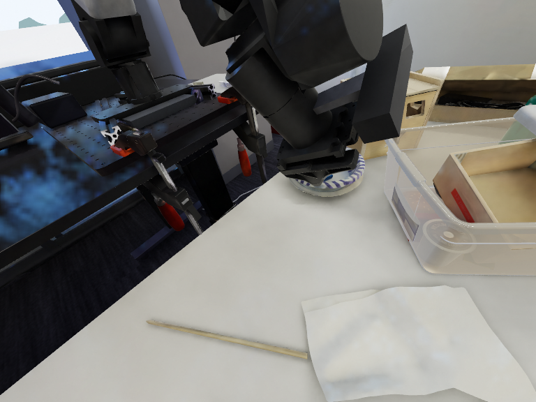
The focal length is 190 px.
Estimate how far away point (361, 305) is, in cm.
23.2
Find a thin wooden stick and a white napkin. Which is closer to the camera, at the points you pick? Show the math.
Thin wooden stick: at (188, 330), depth: about 24.2 cm
White napkin: at (403, 342), depth: about 19.9 cm
Compare the depths: 19.9 < 24.2
Closer: white napkin
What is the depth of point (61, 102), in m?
0.442
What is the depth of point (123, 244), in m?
1.401
